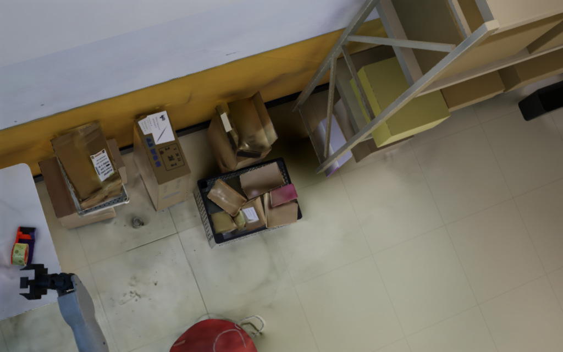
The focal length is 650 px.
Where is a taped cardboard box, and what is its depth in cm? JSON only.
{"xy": [75, 155], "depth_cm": 286.2}
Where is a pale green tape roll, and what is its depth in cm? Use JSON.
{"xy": [20, 257], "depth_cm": 261.4}
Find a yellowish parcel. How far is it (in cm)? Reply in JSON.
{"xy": [225, 220], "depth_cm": 339.7}
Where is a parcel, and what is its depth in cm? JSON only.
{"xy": [280, 211], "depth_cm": 338.4}
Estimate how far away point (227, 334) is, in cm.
350.9
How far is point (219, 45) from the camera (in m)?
2.602
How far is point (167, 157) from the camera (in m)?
2.993
